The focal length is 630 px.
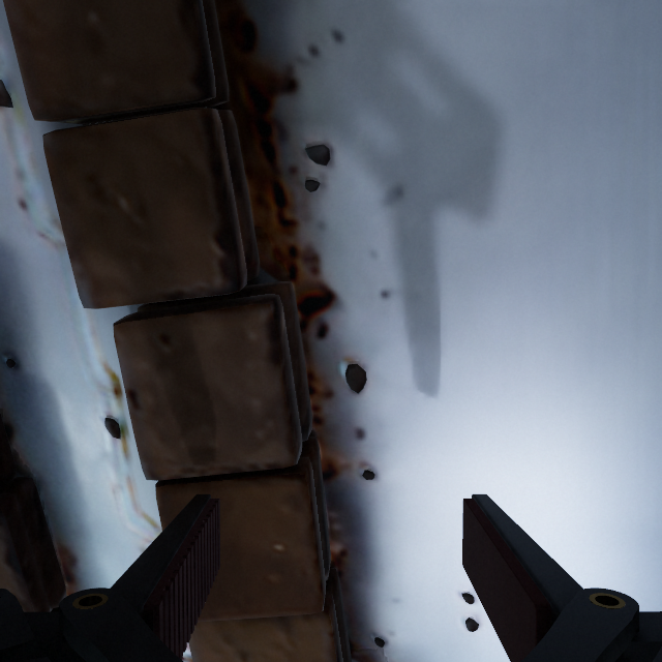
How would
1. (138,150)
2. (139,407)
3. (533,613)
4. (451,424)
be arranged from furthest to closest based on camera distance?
(451,424) → (139,407) → (138,150) → (533,613)

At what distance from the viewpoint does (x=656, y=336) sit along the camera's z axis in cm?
22.2

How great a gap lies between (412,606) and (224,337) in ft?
0.470

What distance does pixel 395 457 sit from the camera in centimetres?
24.5

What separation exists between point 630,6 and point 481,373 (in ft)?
0.415

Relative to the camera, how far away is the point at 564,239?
0.216m

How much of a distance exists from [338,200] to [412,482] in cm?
11.2

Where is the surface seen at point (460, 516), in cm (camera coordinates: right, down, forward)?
(5.1, 7.3, 24.9)

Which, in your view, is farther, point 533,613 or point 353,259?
point 353,259

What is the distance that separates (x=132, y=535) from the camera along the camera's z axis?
0.876 ft

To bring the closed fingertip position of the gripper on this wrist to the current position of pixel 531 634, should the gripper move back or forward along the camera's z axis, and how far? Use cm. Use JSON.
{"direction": "back", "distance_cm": 7.4}

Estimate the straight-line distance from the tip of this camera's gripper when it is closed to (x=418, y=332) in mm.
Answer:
73

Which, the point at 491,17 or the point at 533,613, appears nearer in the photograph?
the point at 533,613

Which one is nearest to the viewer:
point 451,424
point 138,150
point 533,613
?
point 533,613

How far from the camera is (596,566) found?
0.818ft

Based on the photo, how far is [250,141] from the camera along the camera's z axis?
8.55 inches

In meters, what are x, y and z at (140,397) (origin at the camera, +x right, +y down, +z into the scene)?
(-0.064, 0.022, 0.213)

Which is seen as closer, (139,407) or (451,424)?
(139,407)

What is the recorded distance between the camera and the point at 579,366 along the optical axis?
22.8 centimetres

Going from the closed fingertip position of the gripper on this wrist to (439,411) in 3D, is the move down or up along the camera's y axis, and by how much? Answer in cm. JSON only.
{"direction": "up", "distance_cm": 3.1}

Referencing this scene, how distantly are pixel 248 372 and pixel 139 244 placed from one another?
5.4cm

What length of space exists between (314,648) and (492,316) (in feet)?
0.468

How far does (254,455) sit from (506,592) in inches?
3.85

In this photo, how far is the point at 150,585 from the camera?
13.1cm

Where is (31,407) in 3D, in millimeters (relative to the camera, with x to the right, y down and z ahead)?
(-120, 31, 255)

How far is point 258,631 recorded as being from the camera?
244 millimetres

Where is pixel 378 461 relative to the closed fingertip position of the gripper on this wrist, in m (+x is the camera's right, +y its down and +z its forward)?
(0.015, -0.010, 0.045)
